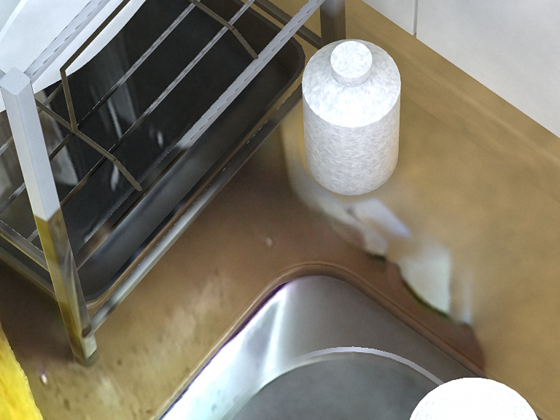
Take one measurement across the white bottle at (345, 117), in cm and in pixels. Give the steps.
Actual size ≈ 5.7 cm
Edges: (303, 117), (399, 117)
Apparent size = 399 − 303 = 96 px
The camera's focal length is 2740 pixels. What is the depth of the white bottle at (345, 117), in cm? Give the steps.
Distance from the camera = focal length × actual size ÷ apparent size = 2740 × 5.7 ÷ 96 = 162.7 cm
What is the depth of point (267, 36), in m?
1.712
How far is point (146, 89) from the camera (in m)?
1.715
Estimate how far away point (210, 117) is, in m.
1.578
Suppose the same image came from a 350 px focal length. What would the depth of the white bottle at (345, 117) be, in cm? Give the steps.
Distance from the camera = focal length × actual size ÷ apparent size = 350 × 5.7 ÷ 96 = 20.8 cm
